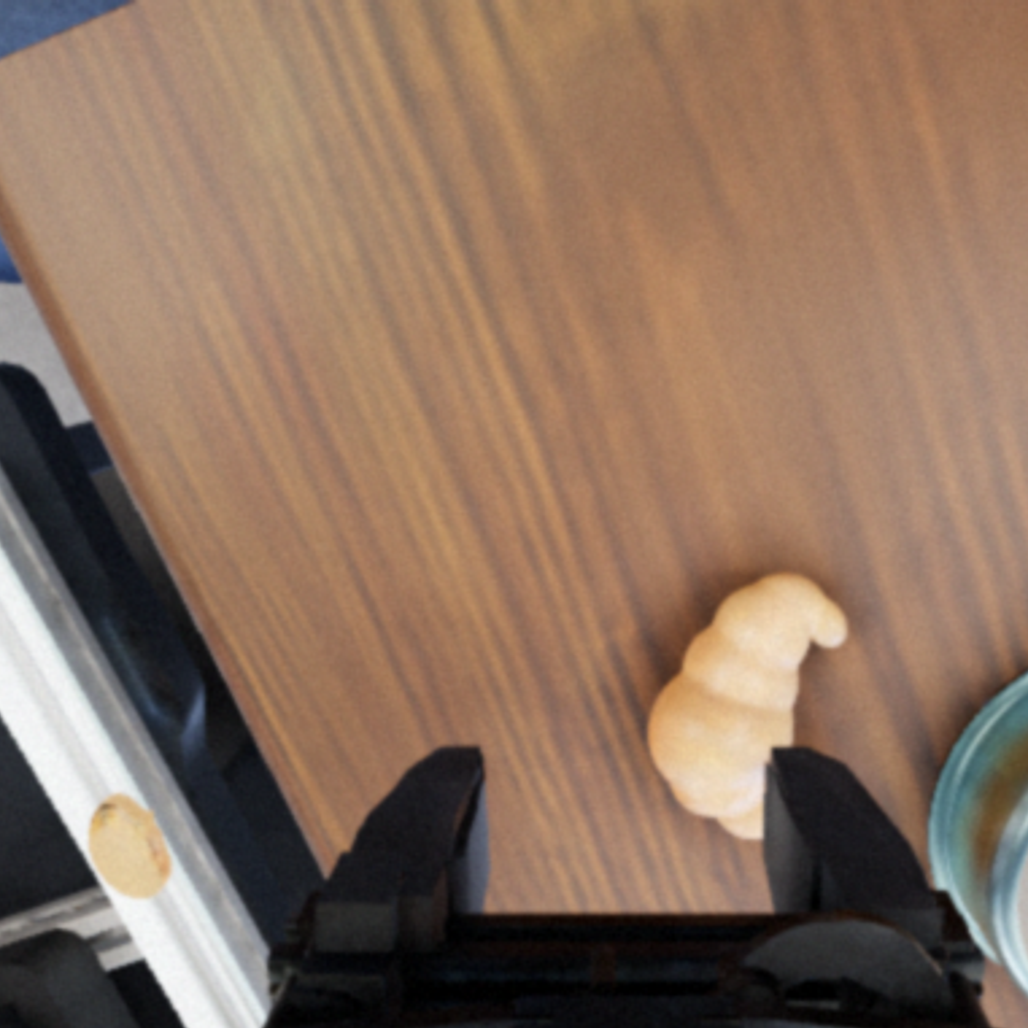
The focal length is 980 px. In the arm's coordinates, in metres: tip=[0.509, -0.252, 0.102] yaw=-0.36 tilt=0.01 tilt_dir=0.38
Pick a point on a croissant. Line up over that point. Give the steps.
Croissant: pixel (732, 746)
Where the gripper would land: (624, 683)
Gap right in the image ≈ 0.024 m
Gap up in the image ≈ -0.003 m
Image right, in the arm's axes = (cos(yaw), sin(yaw)) = (cos(-0.36), sin(-0.36)) = (0.936, -0.352)
Image up, in the arm's axes = (-sin(yaw), cos(yaw)) = (0.352, 0.936)
Move = gap right × image right + gap up × image up = 0.024 × (0.936, -0.352) + (-0.003) × (0.352, 0.936) = (0.021, -0.011) m
Target = tip + move = (0.509, -0.252) + (0.021, -0.011) = (0.530, -0.263) m
Distance to move = √(0.021² + (-0.011)²) = 0.024 m
Lined up before the move (within 0.02 m)? 0.024 ≥ 0.02, so no
